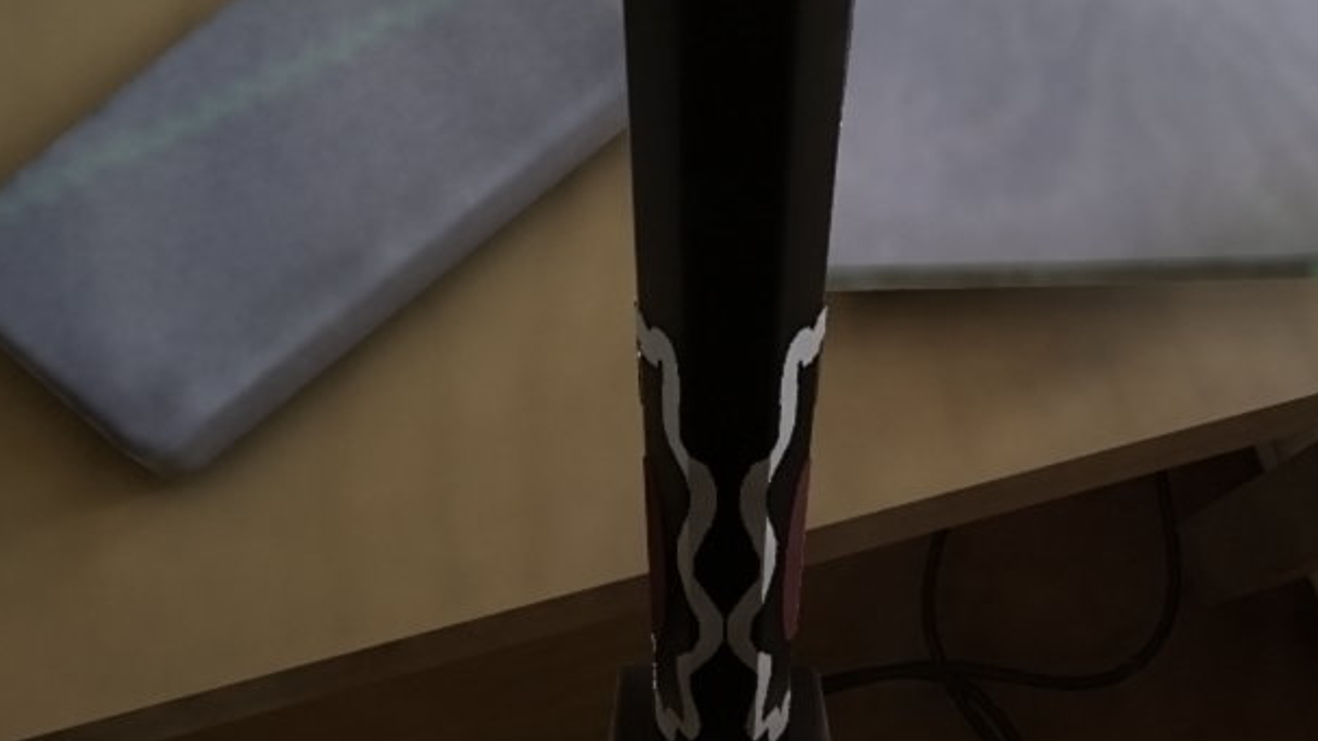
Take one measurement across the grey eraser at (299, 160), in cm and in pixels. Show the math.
True span ≈ 5.6 cm
Endpoints: (193, 29), (411, 299)
Span in the image = √((411 - 193)² + (299 - 29)²) = 347 px
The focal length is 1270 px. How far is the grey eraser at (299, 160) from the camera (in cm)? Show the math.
Distance from the camera = focal length · true span / span in the image = 1270 · 5.6 / 347 = 20.5 cm
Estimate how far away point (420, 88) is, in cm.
19.9
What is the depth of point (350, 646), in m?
0.188
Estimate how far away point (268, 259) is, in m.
0.190
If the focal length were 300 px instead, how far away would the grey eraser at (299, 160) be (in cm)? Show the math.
Distance from the camera = focal length · true span / span in the image = 300 · 5.6 / 347 = 4.8 cm
